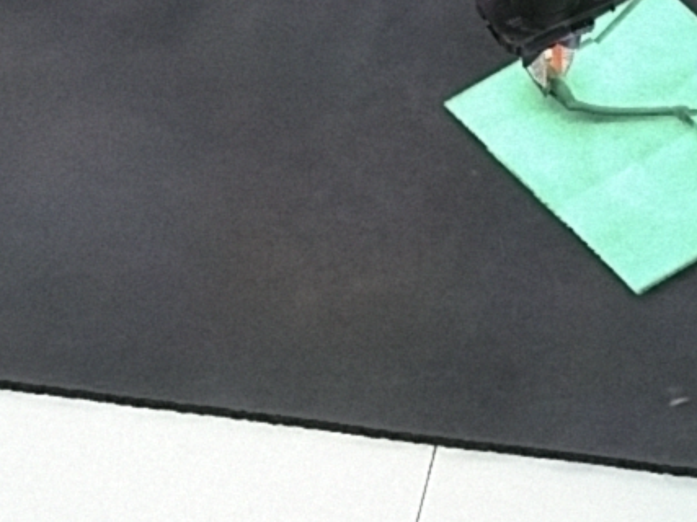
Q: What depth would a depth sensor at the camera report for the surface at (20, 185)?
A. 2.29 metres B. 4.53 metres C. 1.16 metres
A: B
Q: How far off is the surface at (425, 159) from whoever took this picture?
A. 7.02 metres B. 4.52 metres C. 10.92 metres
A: B
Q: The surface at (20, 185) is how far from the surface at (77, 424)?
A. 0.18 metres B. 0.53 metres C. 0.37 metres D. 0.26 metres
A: D
